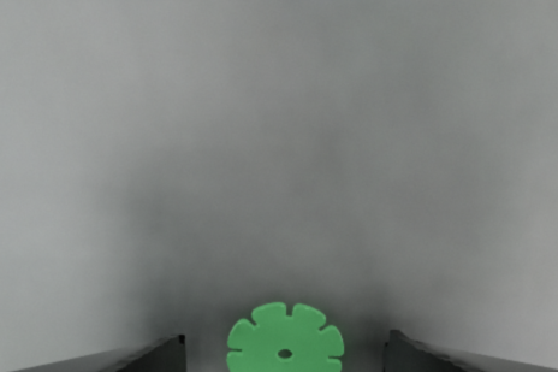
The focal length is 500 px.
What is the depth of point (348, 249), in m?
0.13
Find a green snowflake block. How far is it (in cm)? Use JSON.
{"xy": [275, 367], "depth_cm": 14.2}
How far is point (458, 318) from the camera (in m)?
0.14
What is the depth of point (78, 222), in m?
0.13
